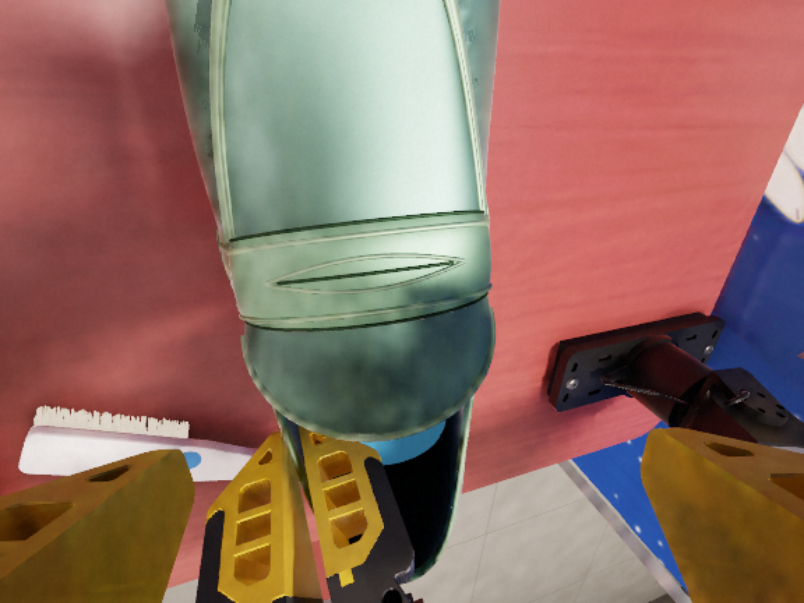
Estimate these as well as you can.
(1) Guess how far pixel (750, 404) is from the lens. Report lengths in cm. Number only.
Solution: 32.4
(2) Estimate how far pixel (468, 268) sits to the left or right of the gripper tips. Report lengths in cm. Number only. Count right as positive.
Solution: 1.8
(3) Which way is pixel (750, 404) from the fingertips, left or right, and how far? Report lengths in cm. Number only. Use signs: + is right.
Solution: 25.3
(4) how much to nudge the hand left or right for pixel (535, 321)
Report lengths in cm. Number only. Count right as positive.
Solution: 11.7
(5) Suppose you drive the end effector forward by 2 cm. Would you still come up short of pixel (468, 268)? Write 1 for yes and 0 for no.
Solution: 1
(6) Is moving up or moving down in the wrist cam view what aims the gripper at pixel (468, 268)?
Solution: up
(7) camera to pixel (535, 321) distance pls
Report lengths in cm. Number only.
Solution: 38.8
